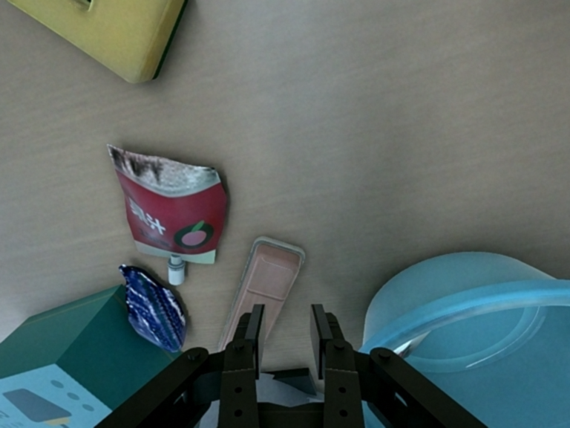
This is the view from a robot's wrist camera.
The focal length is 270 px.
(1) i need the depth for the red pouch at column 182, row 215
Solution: 21.9 cm.
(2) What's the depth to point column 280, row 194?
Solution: 23.4 cm.
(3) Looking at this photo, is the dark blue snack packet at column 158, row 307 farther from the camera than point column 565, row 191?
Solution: Yep.
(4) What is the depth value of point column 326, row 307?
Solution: 29.5 cm.
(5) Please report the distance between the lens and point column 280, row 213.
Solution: 24.3 cm.
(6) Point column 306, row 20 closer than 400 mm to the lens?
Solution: Yep.
